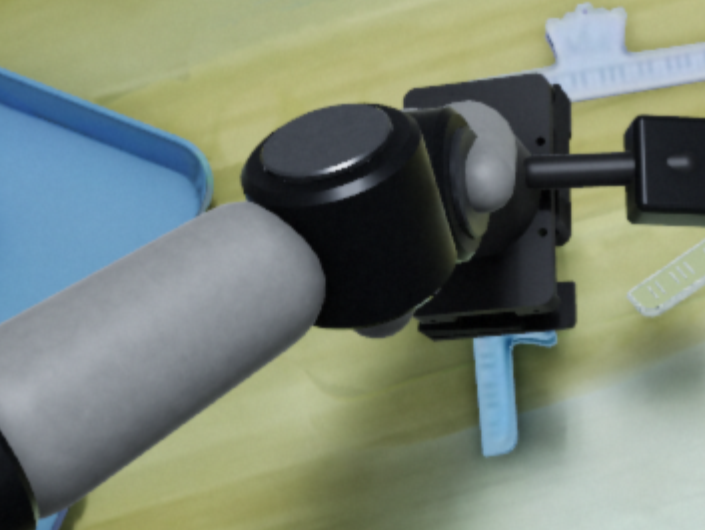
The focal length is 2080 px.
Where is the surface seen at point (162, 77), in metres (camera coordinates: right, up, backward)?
(-0.098, 0.097, -1.089)

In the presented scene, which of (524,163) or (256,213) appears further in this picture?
(524,163)

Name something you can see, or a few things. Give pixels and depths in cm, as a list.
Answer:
- lilac bag clip (582,63): 106.1 cm
- blue bag clip (498,367): 102.4 cm

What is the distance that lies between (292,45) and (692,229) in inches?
8.98

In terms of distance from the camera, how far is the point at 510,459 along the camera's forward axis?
3.345ft

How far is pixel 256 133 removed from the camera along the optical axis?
1.077 m

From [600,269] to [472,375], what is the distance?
0.275 ft

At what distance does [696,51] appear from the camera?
1059 mm

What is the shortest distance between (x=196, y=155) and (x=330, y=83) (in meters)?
0.087

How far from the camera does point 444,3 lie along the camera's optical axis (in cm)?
108.7

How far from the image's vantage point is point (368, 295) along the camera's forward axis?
0.705 meters

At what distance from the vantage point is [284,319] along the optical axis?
688 mm

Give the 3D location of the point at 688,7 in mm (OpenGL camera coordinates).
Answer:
(174, 134, -1075)

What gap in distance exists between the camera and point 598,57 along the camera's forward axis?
3.480 feet

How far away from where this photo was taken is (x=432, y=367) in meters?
1.035

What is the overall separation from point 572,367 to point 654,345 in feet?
0.139
